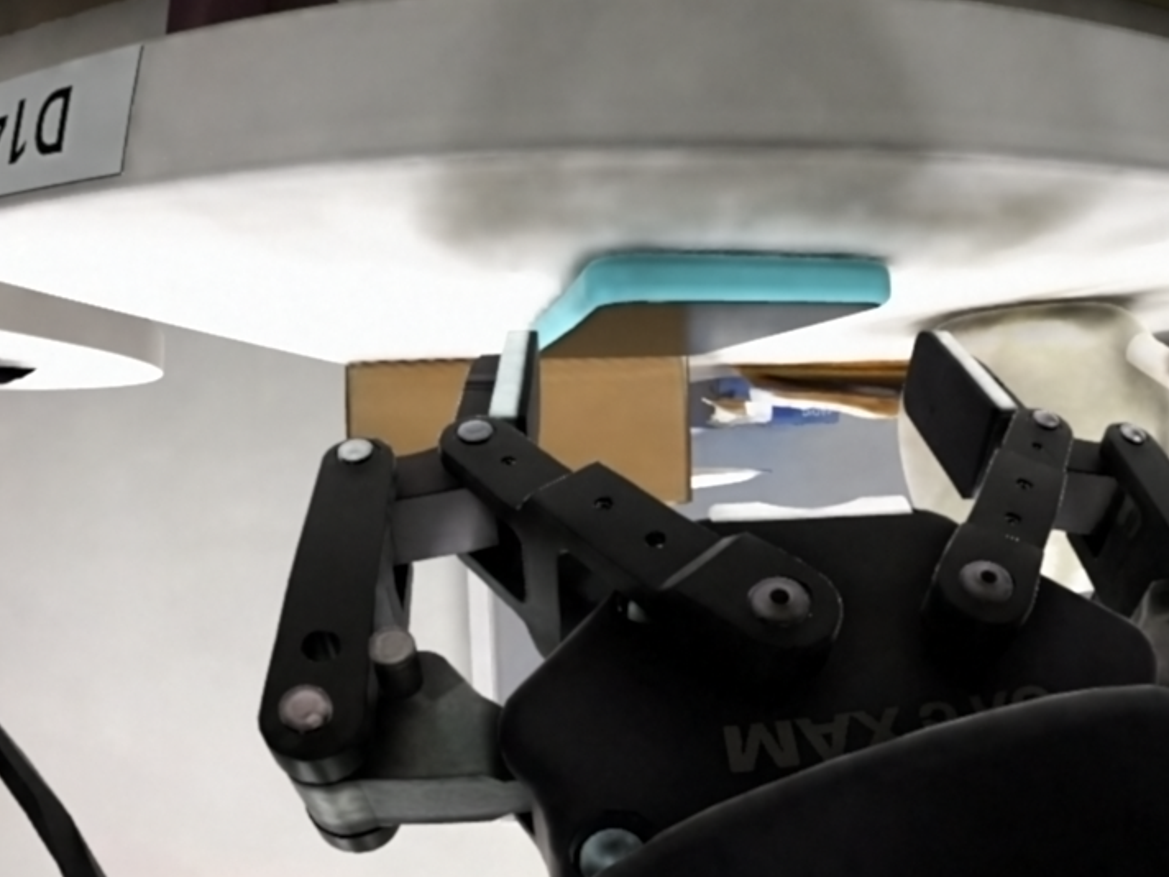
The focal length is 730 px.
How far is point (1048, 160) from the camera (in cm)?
8.6
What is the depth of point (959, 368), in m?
0.133
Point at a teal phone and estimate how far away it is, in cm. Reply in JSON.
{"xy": [754, 304], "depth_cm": 14.7}
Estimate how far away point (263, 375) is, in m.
0.880
